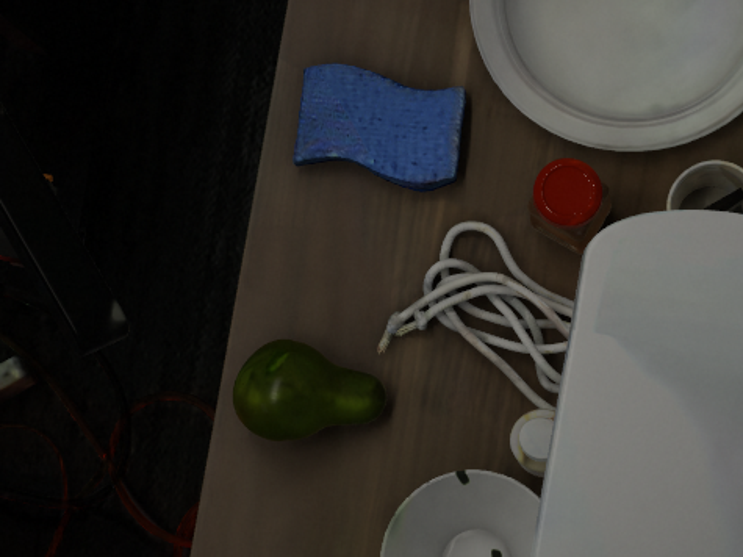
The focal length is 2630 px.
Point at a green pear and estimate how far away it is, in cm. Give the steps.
Pixel: (302, 391)
Edge pixels: (240, 370), (355, 423)
Size in pixels = √((355 − 240)² + (423 − 370)²) = 127 px
True size ≈ 8.4 cm
Distance from the camera = focal length × true size ÷ size in pixels = 2630 × 8.4 ÷ 127 = 174.0 cm
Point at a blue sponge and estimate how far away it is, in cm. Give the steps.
Pixel: (429, 155)
Edge pixels: (298, 112), (459, 142)
Size in pixels = √((459 − 298)² + (142 − 112)²) = 164 px
True size ≈ 11.0 cm
Distance from the camera = focal length × true size ÷ size in pixels = 2630 × 11.0 ÷ 164 = 176.4 cm
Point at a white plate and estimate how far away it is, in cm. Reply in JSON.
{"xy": [662, 0], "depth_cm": 178.9}
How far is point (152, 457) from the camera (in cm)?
281.9
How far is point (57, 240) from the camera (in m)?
1.382
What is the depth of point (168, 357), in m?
2.835
